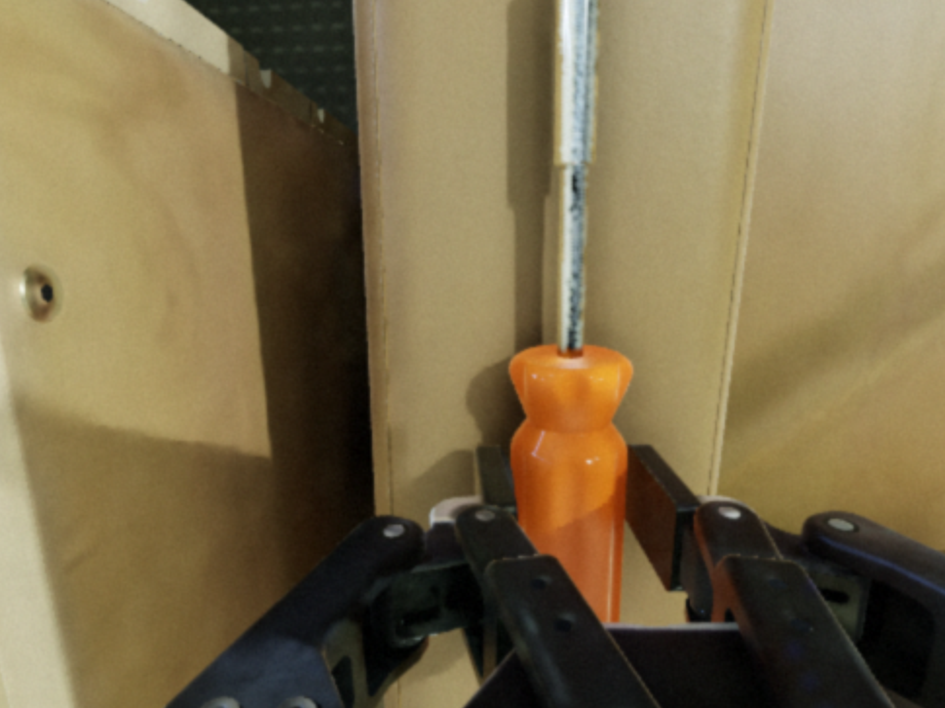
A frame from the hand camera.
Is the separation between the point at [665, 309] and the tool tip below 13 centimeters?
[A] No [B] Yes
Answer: B
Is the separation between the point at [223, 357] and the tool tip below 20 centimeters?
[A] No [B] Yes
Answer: B
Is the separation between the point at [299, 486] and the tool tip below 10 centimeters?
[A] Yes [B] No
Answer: B
